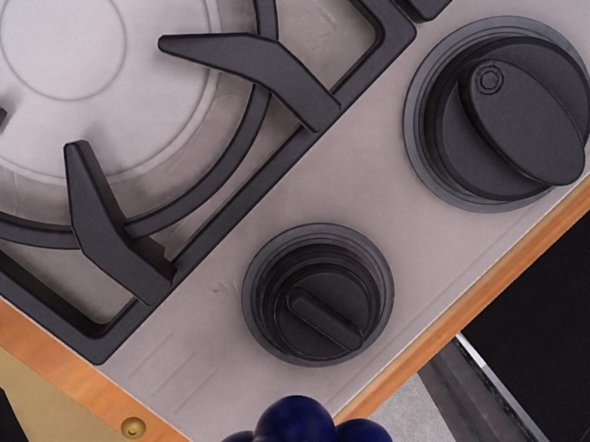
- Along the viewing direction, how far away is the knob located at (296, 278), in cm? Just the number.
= 18.0
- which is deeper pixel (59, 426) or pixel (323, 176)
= pixel (59, 426)
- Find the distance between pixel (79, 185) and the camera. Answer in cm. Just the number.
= 16.1
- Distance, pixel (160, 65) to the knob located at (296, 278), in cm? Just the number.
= 7.5
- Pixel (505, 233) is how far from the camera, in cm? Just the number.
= 19.8
